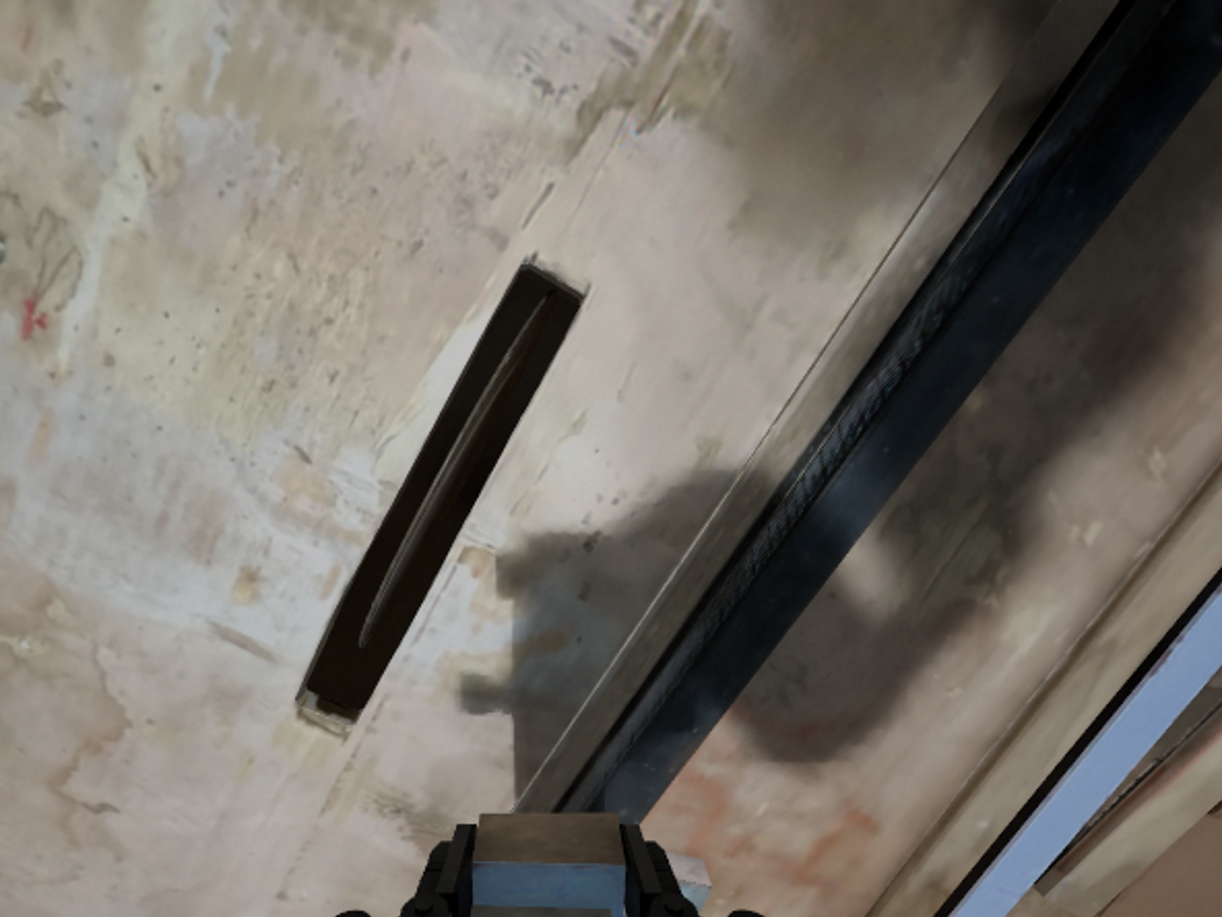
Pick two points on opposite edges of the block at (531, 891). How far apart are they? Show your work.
Physical size ~ 5.0 cm
Endpoints: (473, 891), (625, 891)
Apparent size = 625 - 473 = 152 px
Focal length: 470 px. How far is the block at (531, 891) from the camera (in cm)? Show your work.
Depth = focal length * physical size / apparent size = 470 * 5.0 / 152 = 15.5 cm
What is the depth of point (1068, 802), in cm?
31.8
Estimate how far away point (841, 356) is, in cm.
25.7
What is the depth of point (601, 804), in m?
0.293
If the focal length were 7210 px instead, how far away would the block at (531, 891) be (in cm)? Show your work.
Depth = focal length * physical size / apparent size = 7210 * 5.0 / 152 = 237.2 cm
